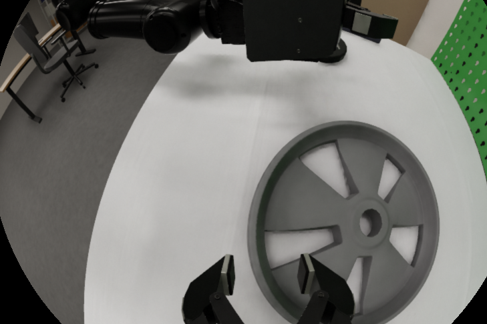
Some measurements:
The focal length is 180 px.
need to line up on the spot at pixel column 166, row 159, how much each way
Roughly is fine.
Left: 0.14 metres; up: 0.05 metres.
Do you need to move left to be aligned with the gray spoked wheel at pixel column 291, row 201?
No.
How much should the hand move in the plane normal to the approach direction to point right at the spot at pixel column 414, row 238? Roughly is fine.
Right: 0.24 metres; down: 0.07 metres.
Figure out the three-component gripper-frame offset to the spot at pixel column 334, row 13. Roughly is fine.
Right: 0.06 metres; up: 0.20 metres; forward: 0.03 metres.
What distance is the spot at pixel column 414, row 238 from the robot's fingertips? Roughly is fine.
~0.26 metres.
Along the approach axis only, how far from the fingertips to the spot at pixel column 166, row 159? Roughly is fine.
~0.14 metres.
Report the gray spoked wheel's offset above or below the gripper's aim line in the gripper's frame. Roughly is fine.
Up: 0.01 metres.
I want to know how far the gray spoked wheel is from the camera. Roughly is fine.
~0.20 metres.
